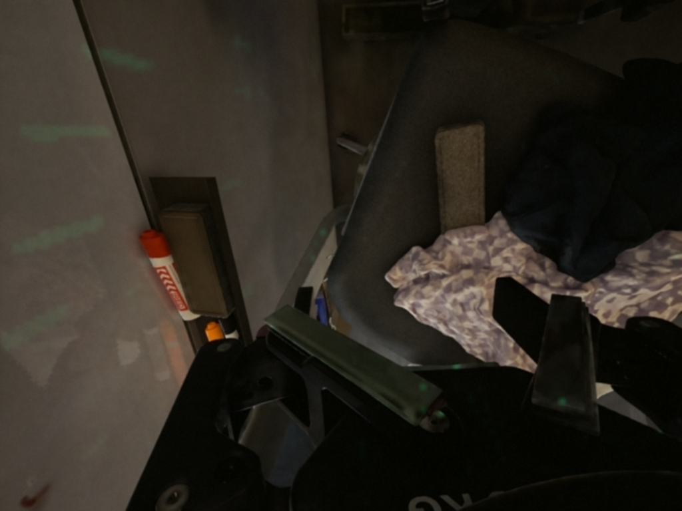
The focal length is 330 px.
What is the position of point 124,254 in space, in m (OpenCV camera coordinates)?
(-0.211, -0.001, 0.323)

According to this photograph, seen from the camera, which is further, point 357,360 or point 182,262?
point 182,262

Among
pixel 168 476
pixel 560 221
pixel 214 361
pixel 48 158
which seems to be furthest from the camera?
pixel 560 221

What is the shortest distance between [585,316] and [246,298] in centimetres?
53.7

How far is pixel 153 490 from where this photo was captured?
0.062m

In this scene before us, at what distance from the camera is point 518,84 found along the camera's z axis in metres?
0.378

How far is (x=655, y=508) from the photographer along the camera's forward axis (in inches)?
1.27

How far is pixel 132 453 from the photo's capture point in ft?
1.108

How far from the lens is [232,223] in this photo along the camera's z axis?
0.524 metres

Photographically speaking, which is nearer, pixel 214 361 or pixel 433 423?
pixel 433 423

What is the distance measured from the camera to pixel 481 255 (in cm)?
44.2

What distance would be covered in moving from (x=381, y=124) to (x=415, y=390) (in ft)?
3.773

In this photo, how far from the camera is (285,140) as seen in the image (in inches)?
29.44

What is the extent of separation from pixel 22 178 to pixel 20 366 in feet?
0.438

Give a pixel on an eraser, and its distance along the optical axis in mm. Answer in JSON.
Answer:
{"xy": [198, 245], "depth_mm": 339}

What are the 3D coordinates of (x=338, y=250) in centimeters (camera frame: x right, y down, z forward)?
(-0.4, -0.8, 51.2)

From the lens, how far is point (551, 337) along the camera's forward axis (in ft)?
0.286

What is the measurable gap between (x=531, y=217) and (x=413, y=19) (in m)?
0.835

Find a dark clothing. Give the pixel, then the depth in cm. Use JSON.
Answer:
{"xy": [579, 209], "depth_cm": 36.0}
